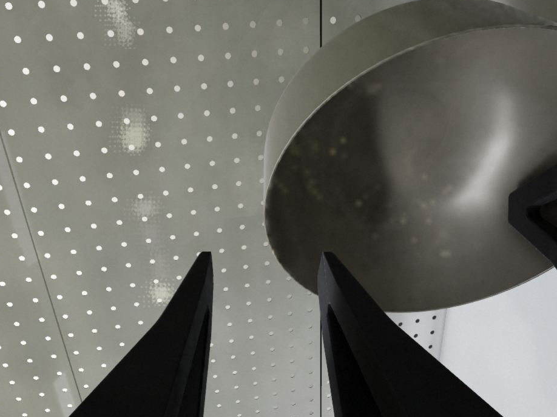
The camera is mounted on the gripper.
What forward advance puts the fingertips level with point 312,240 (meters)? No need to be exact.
around 0.05 m
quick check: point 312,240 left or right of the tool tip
right
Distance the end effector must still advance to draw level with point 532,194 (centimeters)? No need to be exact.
around 4 cm
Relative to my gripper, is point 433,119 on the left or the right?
right
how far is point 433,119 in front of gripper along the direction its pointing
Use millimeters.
around 81 mm
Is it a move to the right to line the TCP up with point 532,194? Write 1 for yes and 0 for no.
1
